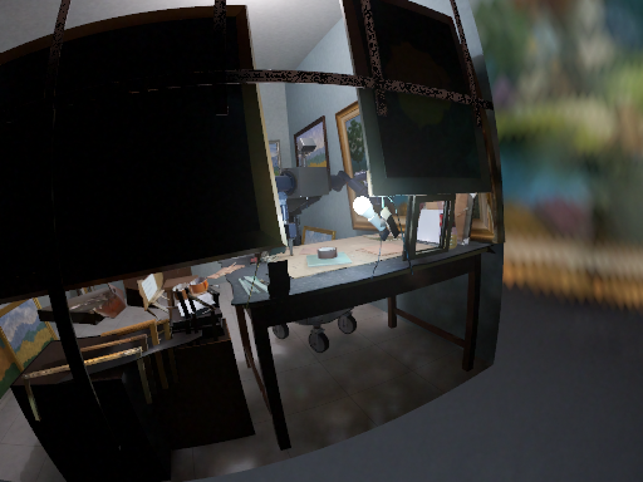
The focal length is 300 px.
How far back from the lens is the light brown sheet located at 391,249 in centimetres? From where the picture was taken, the light brown sheet located at 391,249 is about 156.2 cm away.
I'd like to know how much farther the spot at 457,15 is than the spot at 18,192 from where the camera is. [centimetres] Seen from the camera, the spot at 457,15 lies further off than the spot at 18,192 by about 58.3 cm.
What's the distance from my viewpoint to the glass pane located at 339,260 in centimetres? In camera coordinates, the glass pane located at 339,260 has a depth of 138.8 cm.
Is the spot at 49,94 nearer to the camera than the spot at 431,101, or the other way round? For the spot at 431,101 versus the spot at 49,94, closer to the camera is the spot at 49,94.
Find the depth of the spot at 81,42. [centimetres] The depth of the spot at 81,42 is 65.4 cm.
